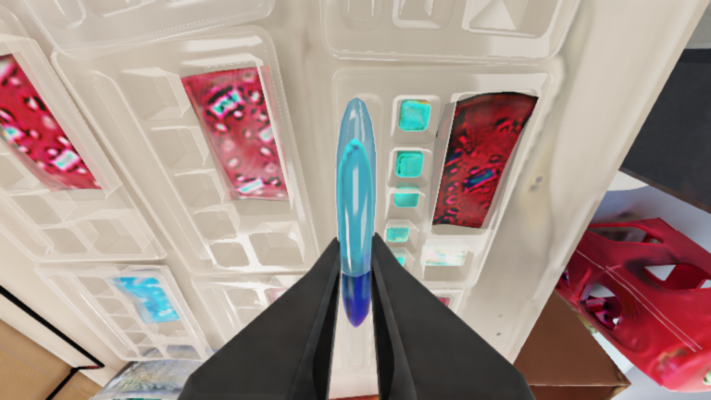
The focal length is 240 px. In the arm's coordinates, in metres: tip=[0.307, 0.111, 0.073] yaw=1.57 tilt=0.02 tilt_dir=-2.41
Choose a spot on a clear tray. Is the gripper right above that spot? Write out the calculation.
Clear tray: pixel (59, 225)
Where the gripper would land: (357, 199)
Error right in the picture ≈ -0.200 m
Error up in the picture ≈ -0.021 m
Picture right, in the arm's axes = (cos(yaw), sin(yaw)) = (cos(1.57), sin(1.57)) = (0.001, 1.000)
Picture up, in the arm's axes = (-sin(yaw), cos(yaw)) = (-1.000, 0.001)
Move = error right × picture right + error up × picture up = -0.200 × (0.001, 1.000) + (-0.021) × (-1.000, 0.001) = (0.021, -0.200) m
Goal = tip + move = (0.307, 0.111) + (0.021, -0.200) = (0.328, -0.089) m
Distance to move = √(0.021² + (-0.200)²) = 0.201 m
Lined up (within 0.02 m)? 0.201 ≥ 0.02, so no
